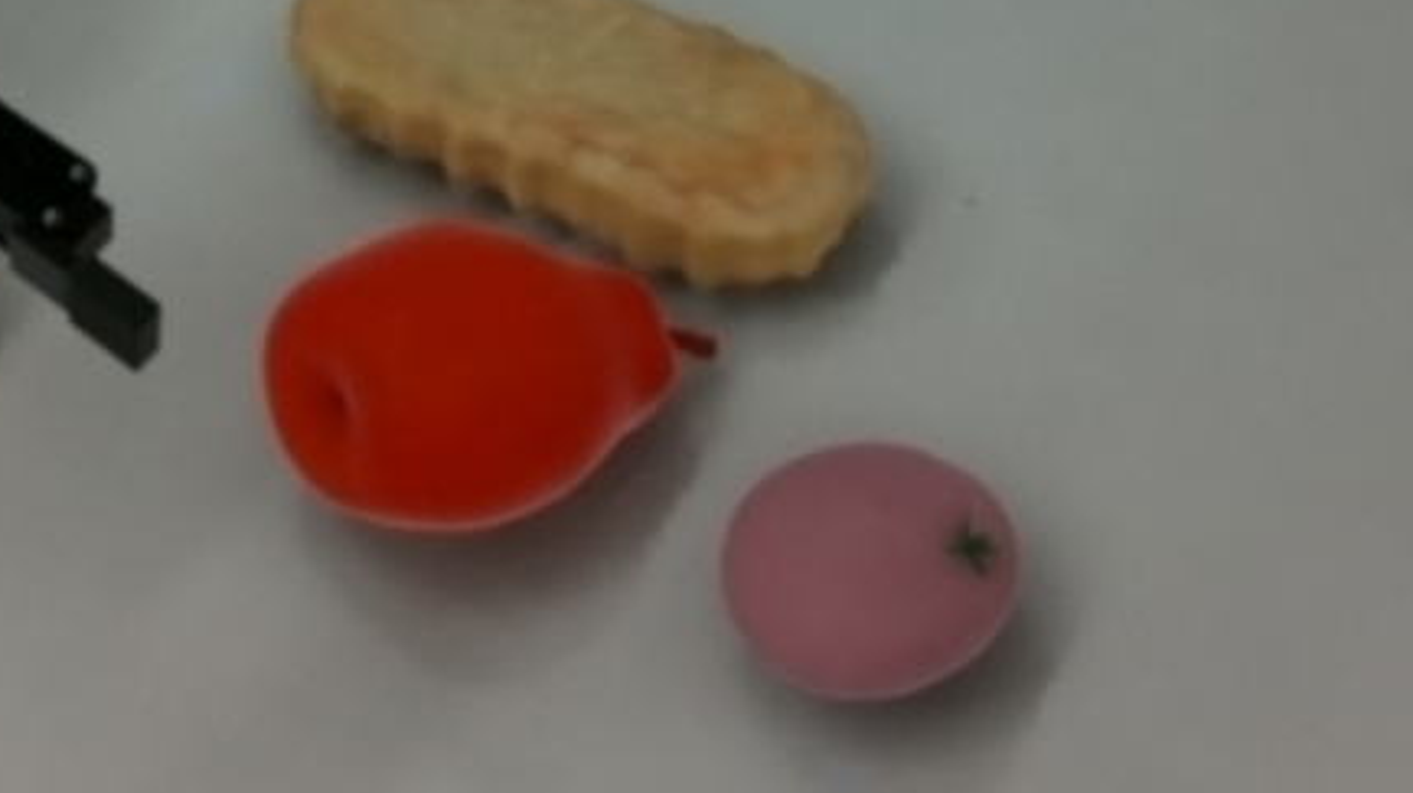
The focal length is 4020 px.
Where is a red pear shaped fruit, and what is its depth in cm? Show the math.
Pixel: (491, 380)
Opposite edges: (316, 494), (572, 257)
Size in pixels = √((572 - 316)² + (494 - 257)²) = 349 px
True size ≈ 7.8 cm
Distance from the camera = focal length × true size / size in pixels = 4020 × 7.8 / 349 = 89.8 cm
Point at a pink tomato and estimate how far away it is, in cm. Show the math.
Pixel: (833, 585)
Opposite edges: (731, 615), (1011, 521)
Size in pixels = √((1011 - 731)² + (615 - 521)²) = 295 px
True size ≈ 6.5 cm
Distance from the camera = focal length × true size / size in pixels = 4020 × 6.5 / 295 = 88.6 cm
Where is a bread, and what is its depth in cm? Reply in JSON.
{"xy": [615, 83], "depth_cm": 96.6}
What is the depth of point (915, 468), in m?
0.865
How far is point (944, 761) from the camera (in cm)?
85.4
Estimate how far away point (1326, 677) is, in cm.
86.7
